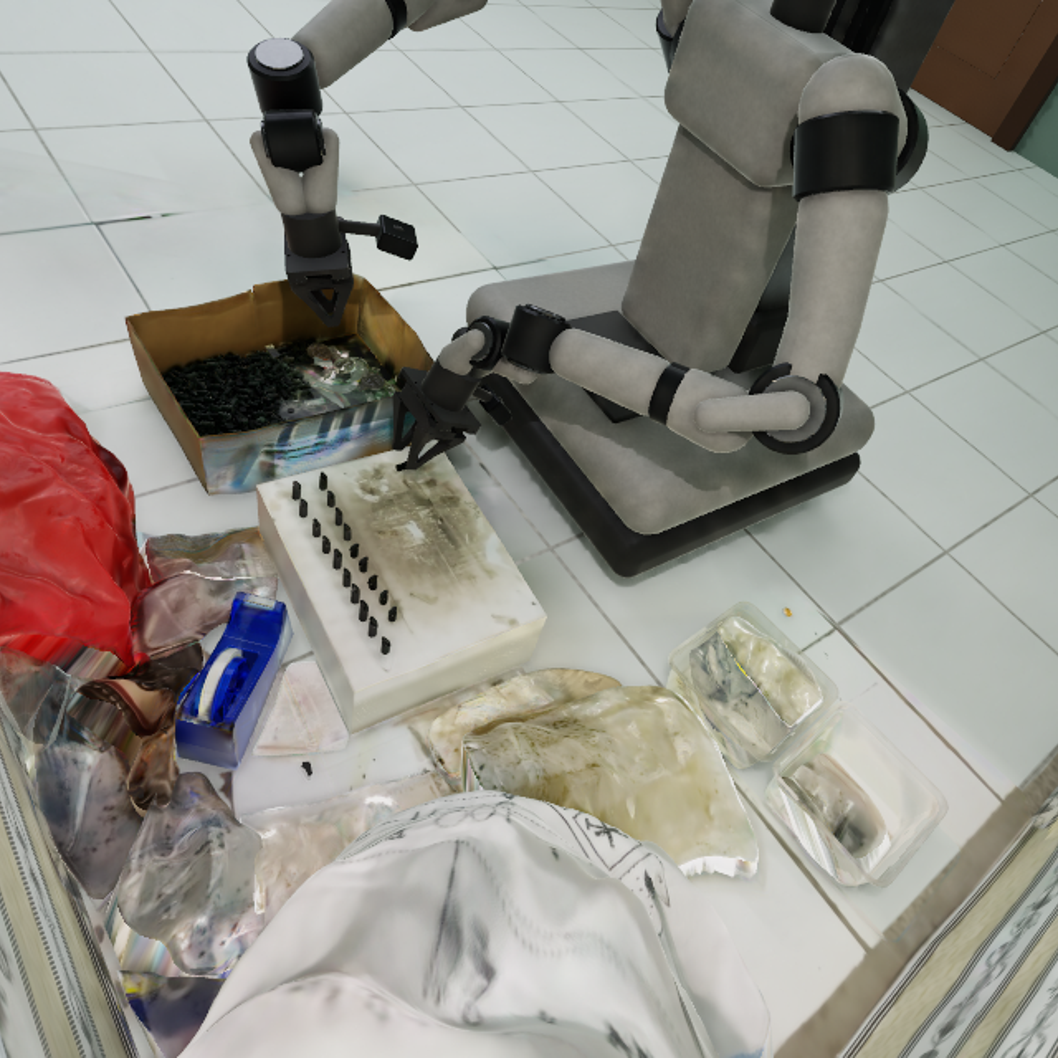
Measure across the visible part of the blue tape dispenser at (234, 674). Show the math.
True size ≈ 17.6 cm
Edge pixels: (199, 761), (267, 598)
Size in pixels = √((267 - 199)² + (761 - 598)²) = 177 px
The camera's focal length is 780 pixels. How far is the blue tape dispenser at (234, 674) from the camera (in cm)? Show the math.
Depth = focal length × true size / size in pixels = 780 × 17.6 / 177 = 77.6 cm
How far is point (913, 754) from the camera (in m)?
1.033
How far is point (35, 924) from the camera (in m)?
0.519
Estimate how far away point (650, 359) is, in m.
0.797
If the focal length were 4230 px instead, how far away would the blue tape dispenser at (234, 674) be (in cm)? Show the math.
Depth = focal length × true size / size in pixels = 4230 × 17.6 / 177 = 420.6 cm
